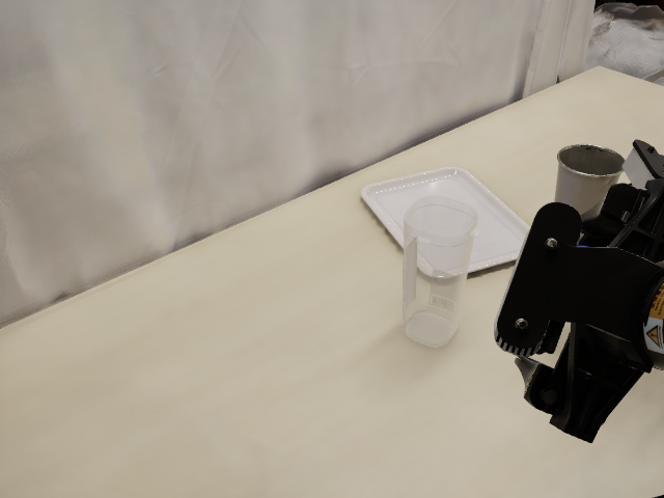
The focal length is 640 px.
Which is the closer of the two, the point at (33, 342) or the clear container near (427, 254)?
the clear container near (427, 254)
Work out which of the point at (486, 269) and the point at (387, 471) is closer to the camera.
the point at (387, 471)
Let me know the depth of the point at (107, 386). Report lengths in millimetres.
724 millimeters
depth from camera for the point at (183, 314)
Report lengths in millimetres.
816 millimeters
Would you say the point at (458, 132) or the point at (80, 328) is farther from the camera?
the point at (458, 132)
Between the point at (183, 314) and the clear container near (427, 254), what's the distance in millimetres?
333 millimeters
